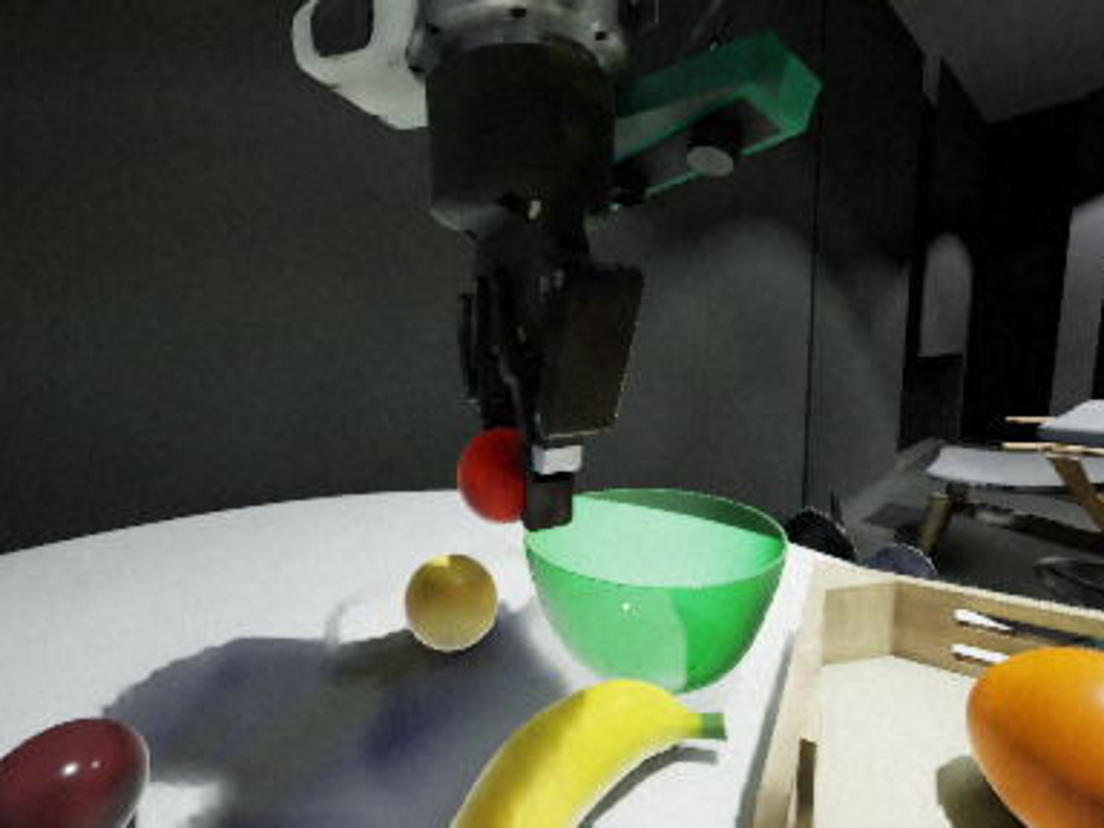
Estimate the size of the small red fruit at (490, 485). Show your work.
Actual size ≈ 3.9 cm
Edges: (490, 429), (490, 522)
Size in pixels = 522 - 429 = 93 px
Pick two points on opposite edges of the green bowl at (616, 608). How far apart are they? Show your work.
Actual size ≈ 12.1 cm
Edges: (526, 560), (767, 611)
Size in pixels = sqrt((767 - 526)^2 + (611 - 560)^2) = 246 px
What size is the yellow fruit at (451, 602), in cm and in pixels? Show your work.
Actual size ≈ 5.7 cm
Edges: (403, 602), (496, 602)
Size in pixels = 496 - 403 = 93 px
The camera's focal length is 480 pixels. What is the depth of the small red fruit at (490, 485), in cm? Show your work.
Depth = focal length * actual size / size in pixels = 480 * 3.9 / 93 = 20.1 cm
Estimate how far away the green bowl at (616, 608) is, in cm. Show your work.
Depth = focal length * actual size / size in pixels = 480 * 12.1 / 246 = 23.6 cm
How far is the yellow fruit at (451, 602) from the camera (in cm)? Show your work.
Depth = focal length * actual size / size in pixels = 480 * 5.7 / 93 = 29.4 cm
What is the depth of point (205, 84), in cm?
68.7
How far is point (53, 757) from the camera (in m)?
0.172
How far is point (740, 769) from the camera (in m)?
0.214
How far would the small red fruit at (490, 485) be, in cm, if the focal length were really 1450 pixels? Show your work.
Depth = focal length * actual size / size in pixels = 1450 * 3.9 / 93 = 60.8 cm
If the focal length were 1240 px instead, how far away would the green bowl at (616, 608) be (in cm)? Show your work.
Depth = focal length * actual size / size in pixels = 1240 * 12.1 / 246 = 61.0 cm
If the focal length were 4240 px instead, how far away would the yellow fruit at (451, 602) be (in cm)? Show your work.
Depth = focal length * actual size / size in pixels = 4240 * 5.7 / 93 = 259.9 cm
